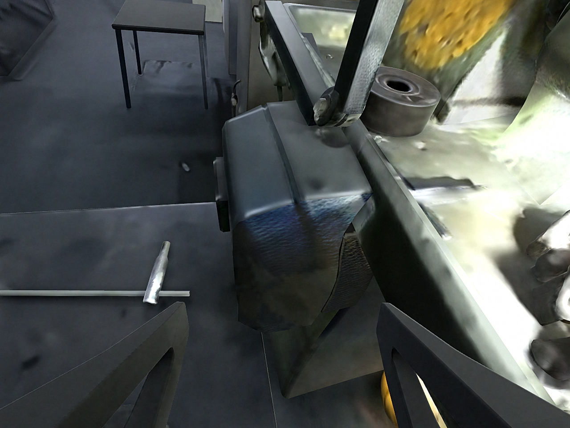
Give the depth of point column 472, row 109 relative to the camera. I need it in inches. 14.2 inches
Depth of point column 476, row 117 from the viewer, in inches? 14.5 inches
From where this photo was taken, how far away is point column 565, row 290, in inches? 7.5 inches
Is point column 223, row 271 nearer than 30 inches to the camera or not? Yes
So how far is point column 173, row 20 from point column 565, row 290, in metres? 1.771 metres
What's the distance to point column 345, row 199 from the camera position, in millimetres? 199 millimetres
